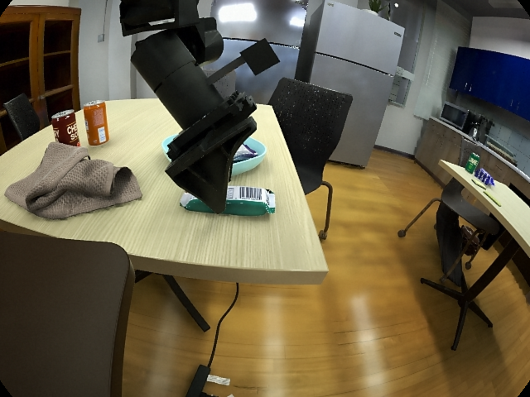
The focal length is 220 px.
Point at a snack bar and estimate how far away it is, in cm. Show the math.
Position in the image: (261, 198)
Edges: (247, 215), (249, 186)
Span in the image = sqrt((249 - 247)**2 + (215 - 186)**2) = 29 px
Physical span ~ 3.9 cm
Depth = focal length * physical span / span in the image = 220 * 3.9 / 29 = 29.6 cm
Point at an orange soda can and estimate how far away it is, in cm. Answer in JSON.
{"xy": [99, 131], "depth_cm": 39.5}
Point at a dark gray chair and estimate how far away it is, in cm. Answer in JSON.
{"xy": [314, 164], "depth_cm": 108.3}
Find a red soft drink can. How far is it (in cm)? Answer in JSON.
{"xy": [63, 120], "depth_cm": 29.1}
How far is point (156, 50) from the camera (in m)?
0.161
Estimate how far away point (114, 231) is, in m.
0.226
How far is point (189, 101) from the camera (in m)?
0.193
